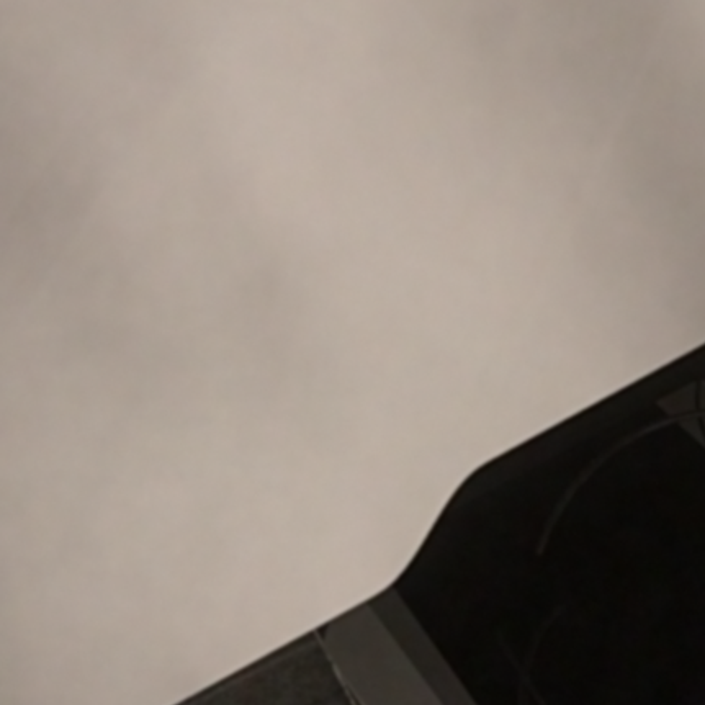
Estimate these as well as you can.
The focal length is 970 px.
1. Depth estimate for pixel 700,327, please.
0.388m
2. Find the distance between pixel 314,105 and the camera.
0.357m
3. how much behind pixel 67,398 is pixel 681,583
0.457m
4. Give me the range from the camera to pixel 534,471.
0.984m
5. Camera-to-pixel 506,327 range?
0.375m
